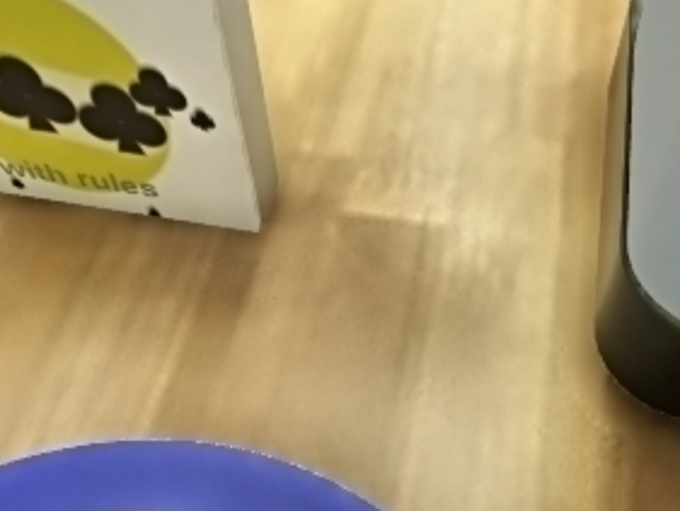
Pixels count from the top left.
The depth offset of the spot at pixel x=393, y=124 relative to the spot at pixel x=606, y=255 is 5.1 centimeters.
The z-distance from the camera to the spot at pixel x=635, y=286 is 15.6 centimeters.
From the lens, the spot at pixel x=110, y=245 is about 21.0 centimeters away.
In this image, the depth of the spot at pixel x=81, y=180 is roughly 21.0 centimeters.
